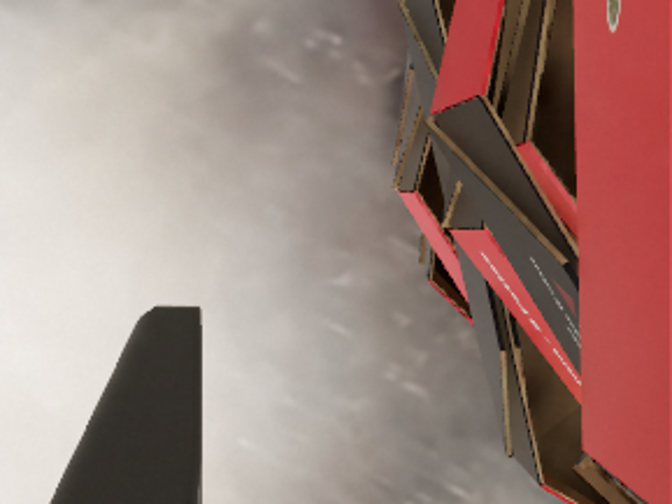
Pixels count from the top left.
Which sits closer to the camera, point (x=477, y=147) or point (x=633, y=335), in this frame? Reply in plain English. Looking at point (x=477, y=147) and point (x=633, y=335), what sits nearer the lens is point (x=633, y=335).
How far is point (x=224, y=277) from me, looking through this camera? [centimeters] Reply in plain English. Measured from the camera, point (x=224, y=277) is 63.2 cm away.
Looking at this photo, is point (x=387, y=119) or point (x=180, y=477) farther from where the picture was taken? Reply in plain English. Ranking point (x=387, y=119) and point (x=180, y=477) by depth, the farther comes out as point (x=387, y=119).
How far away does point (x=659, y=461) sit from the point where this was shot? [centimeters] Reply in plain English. The camera sees point (x=659, y=461) at a depth of 13.4 cm.
